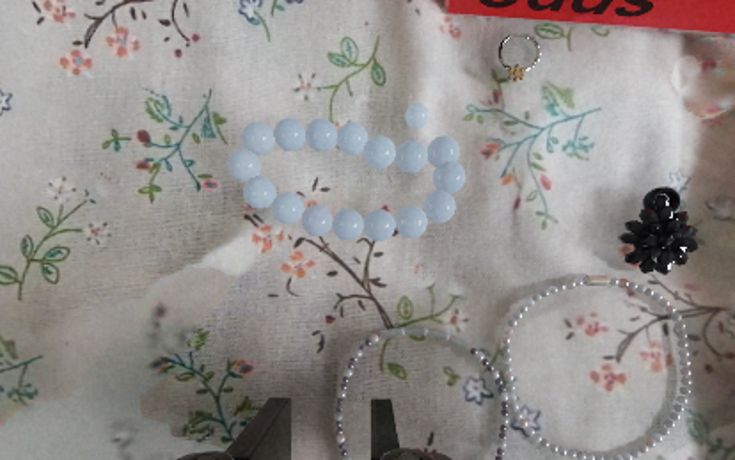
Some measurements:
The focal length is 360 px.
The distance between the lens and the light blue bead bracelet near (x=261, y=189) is 12.3 cm.
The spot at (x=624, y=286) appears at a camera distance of 11.9 cm.
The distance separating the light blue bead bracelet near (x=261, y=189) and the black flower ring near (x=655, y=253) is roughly 13.1 cm.
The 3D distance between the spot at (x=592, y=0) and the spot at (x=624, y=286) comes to 9.6 cm.
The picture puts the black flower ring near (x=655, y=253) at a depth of 11.5 cm.
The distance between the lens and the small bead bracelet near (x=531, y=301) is 11.9 cm.
